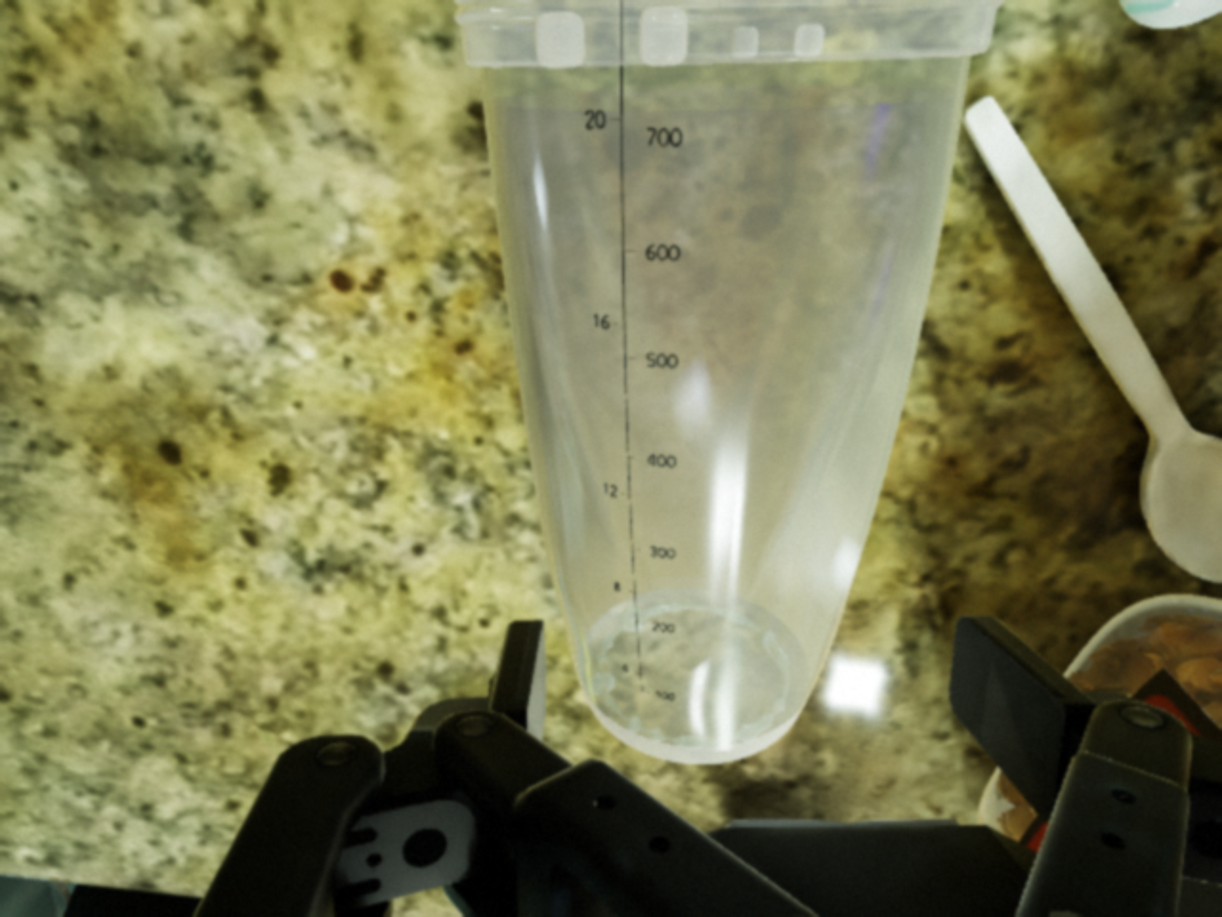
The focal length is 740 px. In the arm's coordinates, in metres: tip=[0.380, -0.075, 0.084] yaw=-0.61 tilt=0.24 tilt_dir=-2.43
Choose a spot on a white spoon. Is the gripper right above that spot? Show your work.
White spoon: at (1175, 446)
Going straight down, the gripper lands at: (713, 480)
Offset right in the image: about 0.135 m
Offset up in the image: about 0.016 m
Image right, in the arm's axes = (cos(yaw), sin(yaw)) = (cos(-0.61), sin(-0.61)) = (0.820, -0.573)
Image up, in the arm's axes = (-sin(yaw), cos(yaw)) = (0.573, 0.820)
Move = offset right * image right + offset up * image up = 0.135 * (0.820, -0.573) + 0.016 * (0.573, 0.820) = (0.120, -0.064) m
New position = tip + move = (0.380, -0.075) + (0.120, -0.064) = (0.500, -0.139) m
Distance to move = sqrt(0.120^2 + (-0.064)^2) = 0.136 m
Lined up (within 0.02 m)? 0.136 >= 0.02, so no
